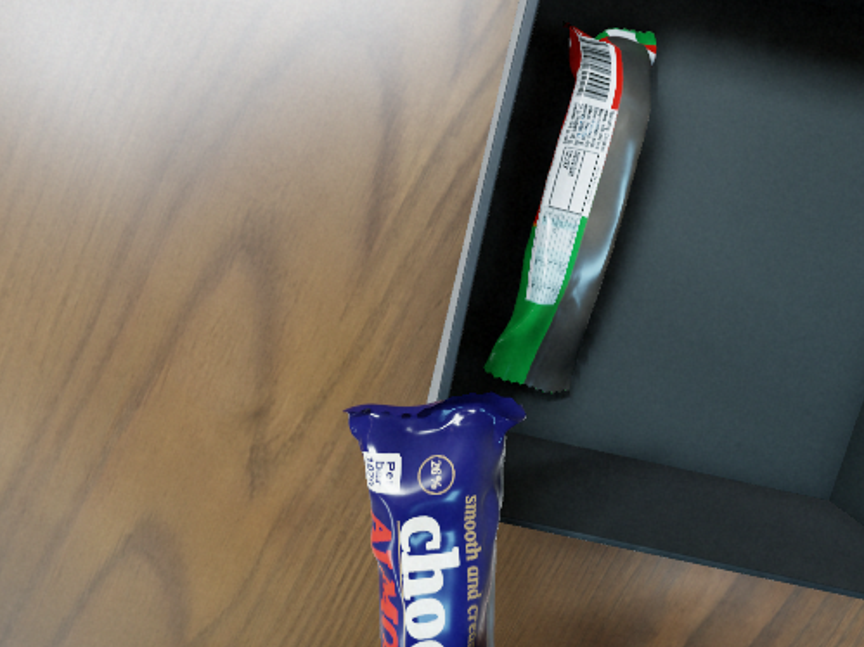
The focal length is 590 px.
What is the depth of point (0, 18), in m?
0.23
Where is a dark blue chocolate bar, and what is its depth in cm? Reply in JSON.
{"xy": [421, 542], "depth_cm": 12.1}
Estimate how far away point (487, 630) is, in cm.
14.0
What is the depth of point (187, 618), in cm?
26.4
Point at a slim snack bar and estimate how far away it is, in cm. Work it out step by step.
Location: (546, 322)
Edges: (533, 387), (615, 27)
Apparent size = sqrt((615 - 533)**2 + (387 - 27)**2) = 369 px
Physical size ~ 13.3 cm
Distance from the camera = focal length * physical size / apparent size = 590 * 13.3 / 369 = 21.3 cm
